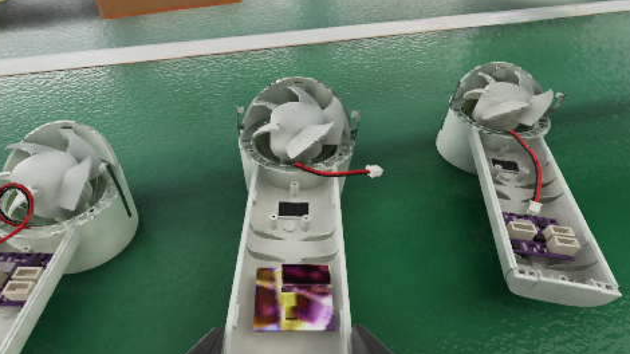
**Question:** Figure out whether the circuit board at <282, 309> or the white handheld fan at <315, 150> is nearer the camera.
**Answer:** The circuit board

**Question:** How wide do my fingers need to spread to hold the circuit board at <282, 309>?
**Answer:** 2.9 centimeters

**Question:** Camera distance of the purple circuit board at <526, 236>?
**Answer:** 16.0 centimeters

